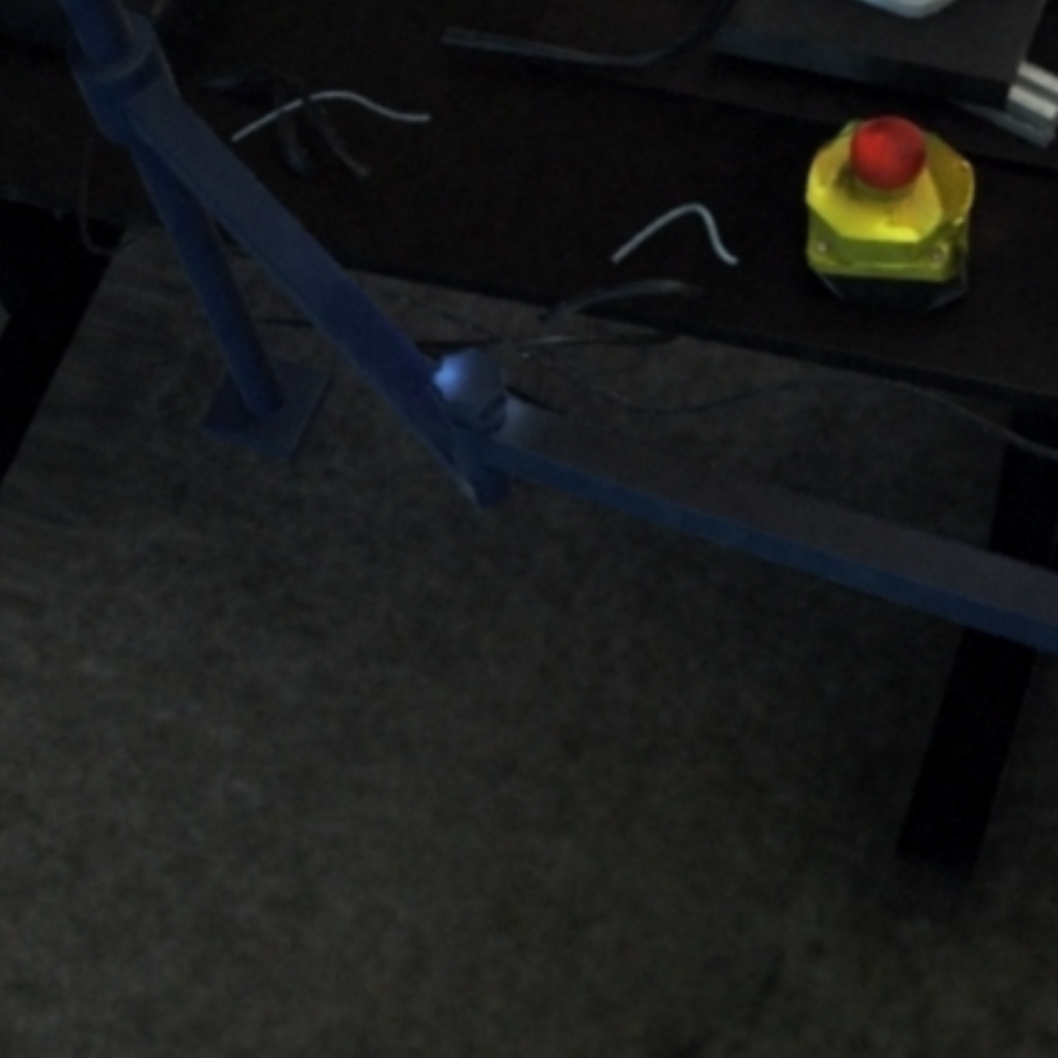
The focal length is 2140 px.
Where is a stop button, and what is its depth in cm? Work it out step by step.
Pixel: (876, 221)
Edges: (808, 209), (968, 218)
Apparent size = √((968 − 808)² + (218 − 209)²) = 160 px
Actual size ≈ 8.1 cm
Distance from the camera = focal length × actual size / apparent size = 2140 × 8.1 / 160 = 108.3 cm
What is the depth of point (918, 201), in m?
1.111
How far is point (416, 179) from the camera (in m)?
1.273
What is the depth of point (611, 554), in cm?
196.5
